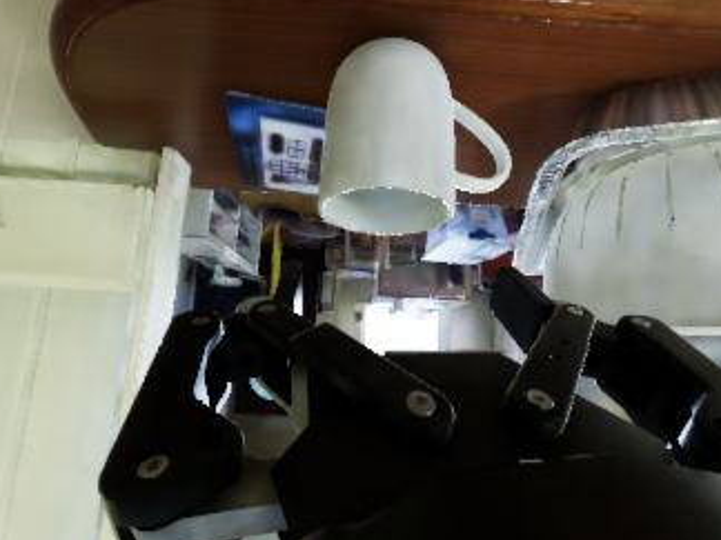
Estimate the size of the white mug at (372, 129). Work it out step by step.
Real span ≈ 10.8 cm
Opposite edges: (333, 80), (446, 221)
Apparent span = √((446 - 333)² + (221 - 80)²) = 181 px
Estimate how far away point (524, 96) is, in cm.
26.1
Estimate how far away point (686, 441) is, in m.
0.082
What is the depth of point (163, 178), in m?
0.342
